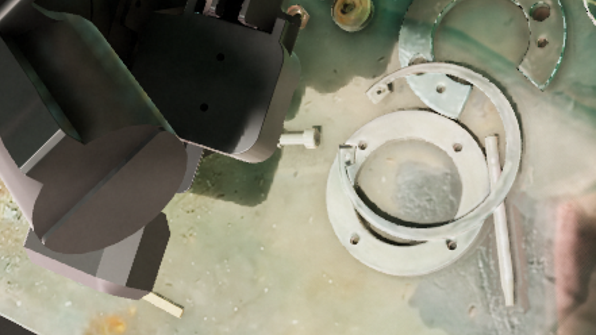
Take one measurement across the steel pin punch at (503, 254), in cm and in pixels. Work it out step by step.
True size: about 4.7 cm
Opposite edges: (498, 205), (510, 306)
Size in pixels = sqrt((510 - 498)^2 + (306 - 205)^2) = 102 px
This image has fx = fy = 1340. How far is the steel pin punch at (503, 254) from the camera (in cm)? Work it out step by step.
Distance from the camera = focal length * true size / size in pixels = 1340 * 4.7 / 102 = 61.7 cm
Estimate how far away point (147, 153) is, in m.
0.44
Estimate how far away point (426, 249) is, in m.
0.64
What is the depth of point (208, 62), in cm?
51.0
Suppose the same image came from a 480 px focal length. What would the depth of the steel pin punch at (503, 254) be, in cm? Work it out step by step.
Distance from the camera = focal length * true size / size in pixels = 480 * 4.7 / 102 = 22.1 cm
